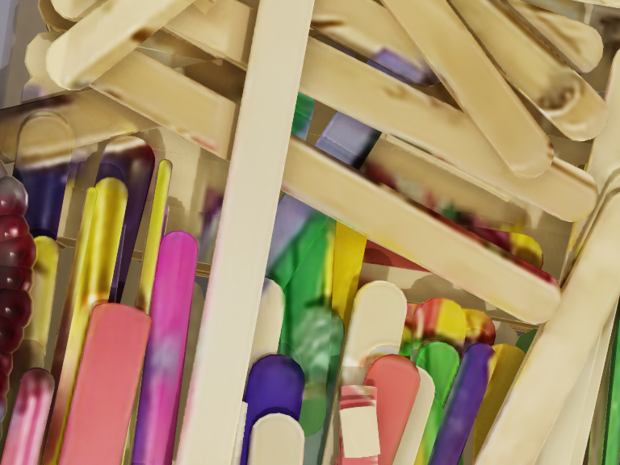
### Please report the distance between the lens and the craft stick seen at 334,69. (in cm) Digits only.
46.8

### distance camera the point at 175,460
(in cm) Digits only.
45.8

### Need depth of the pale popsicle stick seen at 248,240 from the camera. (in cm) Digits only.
45.9

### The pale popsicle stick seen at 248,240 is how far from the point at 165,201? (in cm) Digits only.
1.7

